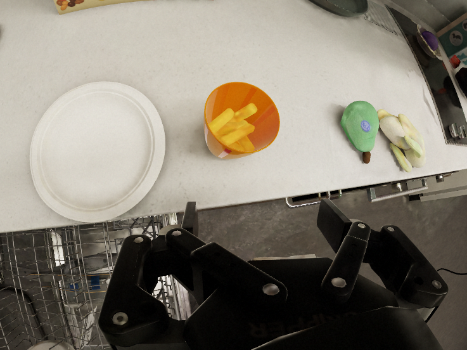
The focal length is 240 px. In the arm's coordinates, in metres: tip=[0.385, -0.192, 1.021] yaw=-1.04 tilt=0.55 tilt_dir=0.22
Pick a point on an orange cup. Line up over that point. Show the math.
Orange cup: pixel (220, 97)
Spot straight below the gripper: (183, 219)
Error right in the picture ≈ -0.011 m (as if seen from straight overhead; perspective puts the point's pixel right of the landing spot)
Error up in the picture ≈ 0.120 m
Picture right, in the arm's axes = (cos(yaw), sin(yaw)) = (cos(-1.04), sin(-1.04)) = (0.506, -0.862)
Picture up, in the arm's axes = (-sin(yaw), cos(yaw)) = (0.862, 0.506)
Move = error right * picture right + error up * picture up = -0.011 * (0.506, -0.862) + 0.120 * (0.862, 0.506) = (0.098, 0.070) m
Target = tip + move = (0.385, -0.192) + (0.098, 0.070) = (0.483, -0.122) m
Distance to move = sqrt(0.098^2 + 0.070^2) = 0.120 m
Lined up before moving (within 0.02 m)? 0.120 >= 0.02, so no
